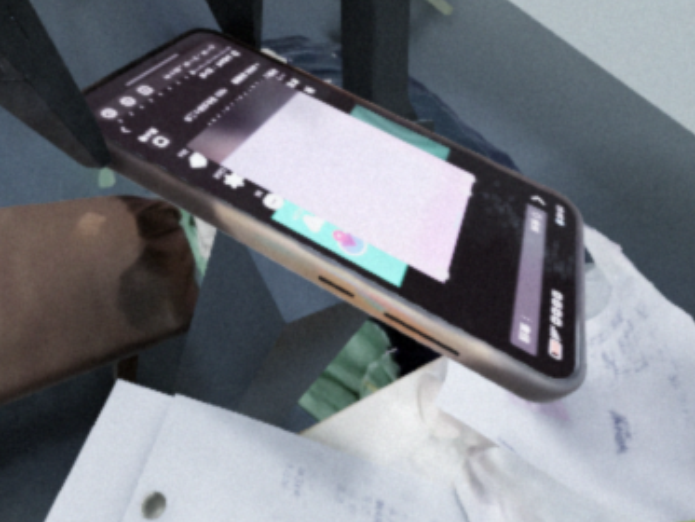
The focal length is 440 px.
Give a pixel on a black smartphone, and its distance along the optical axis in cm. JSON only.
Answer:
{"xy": [312, 168], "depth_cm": 13.9}

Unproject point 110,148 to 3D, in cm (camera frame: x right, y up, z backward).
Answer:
(-7.0, 3.4, -11.9)

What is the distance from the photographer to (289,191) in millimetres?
131

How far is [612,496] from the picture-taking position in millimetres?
347

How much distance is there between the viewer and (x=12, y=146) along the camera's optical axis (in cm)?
117.5

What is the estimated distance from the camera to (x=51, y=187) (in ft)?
3.800

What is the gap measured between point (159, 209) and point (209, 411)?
1.695ft

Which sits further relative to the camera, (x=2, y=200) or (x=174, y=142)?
(x=2, y=200)

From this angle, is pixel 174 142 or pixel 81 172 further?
pixel 81 172

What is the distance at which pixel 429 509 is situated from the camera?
0.346m

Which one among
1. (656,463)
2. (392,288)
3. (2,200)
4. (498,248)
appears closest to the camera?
(392,288)

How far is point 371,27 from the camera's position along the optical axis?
278mm

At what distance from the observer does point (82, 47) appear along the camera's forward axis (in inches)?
59.61

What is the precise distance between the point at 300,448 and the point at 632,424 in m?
0.248

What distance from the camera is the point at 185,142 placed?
0.423ft

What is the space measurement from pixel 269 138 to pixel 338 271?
0.054 meters

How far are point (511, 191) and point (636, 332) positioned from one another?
320 mm

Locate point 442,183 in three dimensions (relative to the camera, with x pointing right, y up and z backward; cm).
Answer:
(3.2, 2.9, -15.5)
